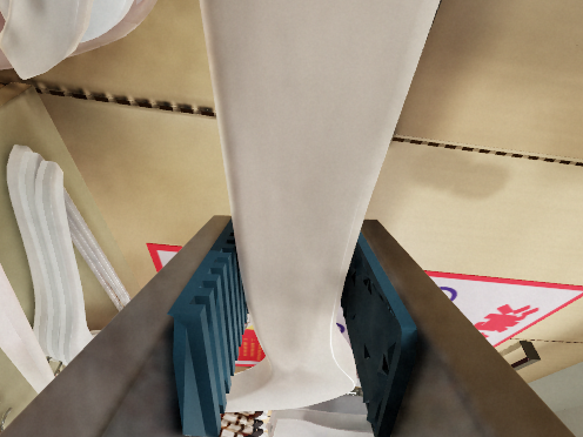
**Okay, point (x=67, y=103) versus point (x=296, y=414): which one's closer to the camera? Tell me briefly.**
Point (x=67, y=103), I think.

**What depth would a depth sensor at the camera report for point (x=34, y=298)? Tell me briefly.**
36.5 centimetres or so.

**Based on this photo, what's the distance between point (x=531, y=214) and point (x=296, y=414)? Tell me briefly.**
Best guess: 68.7 centimetres.

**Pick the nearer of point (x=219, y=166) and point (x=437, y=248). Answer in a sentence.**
Point (x=219, y=166) is closest.

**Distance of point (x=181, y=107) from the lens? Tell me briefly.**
38.4 centimetres.

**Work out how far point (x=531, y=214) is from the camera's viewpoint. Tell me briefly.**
Around 48.1 centimetres.

